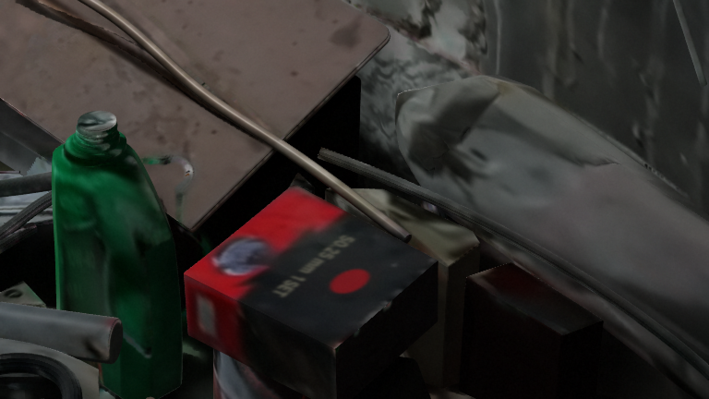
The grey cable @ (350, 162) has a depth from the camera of 1.8 metres.
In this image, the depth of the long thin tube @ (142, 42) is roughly 1.9 metres.
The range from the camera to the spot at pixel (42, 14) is 1.9 metres.
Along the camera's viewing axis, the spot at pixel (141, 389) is 1.8 metres out.
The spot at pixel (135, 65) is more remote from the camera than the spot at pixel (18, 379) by 0.4 metres.
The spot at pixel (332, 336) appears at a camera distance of 1.6 metres.
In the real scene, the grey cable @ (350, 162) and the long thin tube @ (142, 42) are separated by 0.2 metres, point to point.
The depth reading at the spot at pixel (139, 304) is 1.8 metres.
